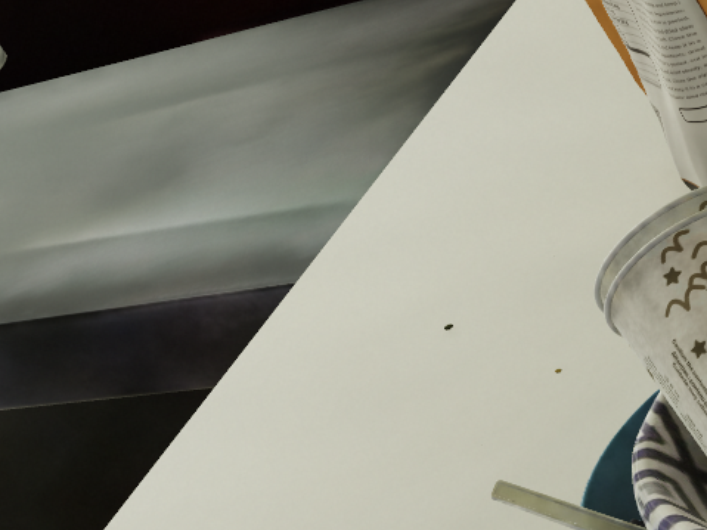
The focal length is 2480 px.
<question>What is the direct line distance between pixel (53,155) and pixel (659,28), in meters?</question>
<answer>1.5</answer>
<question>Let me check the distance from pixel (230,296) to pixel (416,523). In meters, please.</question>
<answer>1.0</answer>
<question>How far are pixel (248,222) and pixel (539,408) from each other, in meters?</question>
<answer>1.1</answer>
